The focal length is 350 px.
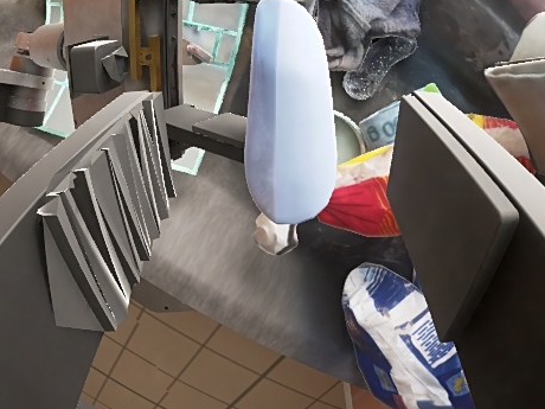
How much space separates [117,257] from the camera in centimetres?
5.8

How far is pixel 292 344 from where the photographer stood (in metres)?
0.476

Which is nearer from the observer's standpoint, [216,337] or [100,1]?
[100,1]

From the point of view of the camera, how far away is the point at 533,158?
0.924 ft

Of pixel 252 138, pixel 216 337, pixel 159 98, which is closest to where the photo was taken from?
pixel 159 98

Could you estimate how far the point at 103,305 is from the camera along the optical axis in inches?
1.99

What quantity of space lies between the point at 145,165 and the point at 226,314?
0.426 meters

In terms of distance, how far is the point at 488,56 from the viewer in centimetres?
36.1

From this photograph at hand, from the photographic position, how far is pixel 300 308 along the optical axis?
1.608ft

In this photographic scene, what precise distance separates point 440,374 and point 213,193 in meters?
0.398

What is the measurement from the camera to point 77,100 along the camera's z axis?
215 millimetres

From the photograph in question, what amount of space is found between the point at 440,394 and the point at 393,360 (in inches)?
3.42

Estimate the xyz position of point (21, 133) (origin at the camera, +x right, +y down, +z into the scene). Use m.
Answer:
(-0.361, -0.096, 0.409)

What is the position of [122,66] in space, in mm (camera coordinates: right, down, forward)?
(-75, -67, 154)

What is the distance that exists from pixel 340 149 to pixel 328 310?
9.35 inches

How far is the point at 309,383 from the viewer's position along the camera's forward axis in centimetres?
161.3

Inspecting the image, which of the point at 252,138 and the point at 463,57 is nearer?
the point at 252,138
